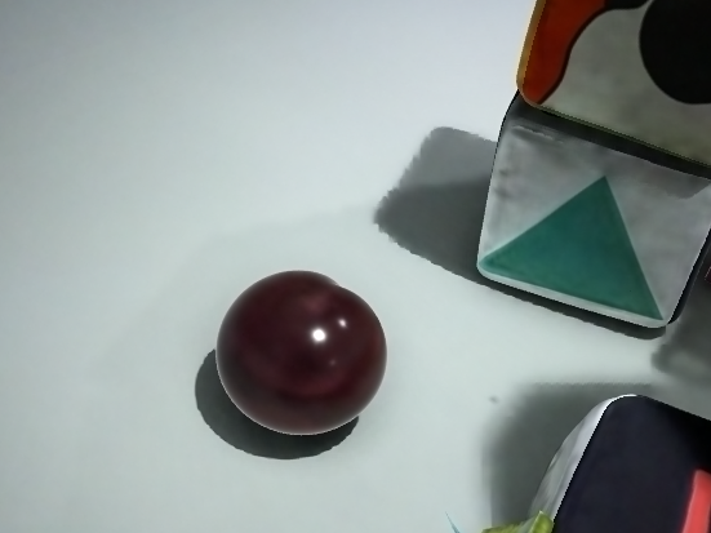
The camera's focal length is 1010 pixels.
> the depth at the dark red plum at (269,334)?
30.0 centimetres
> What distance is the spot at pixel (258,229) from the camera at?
39.5 centimetres
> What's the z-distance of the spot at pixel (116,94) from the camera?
44.5 centimetres
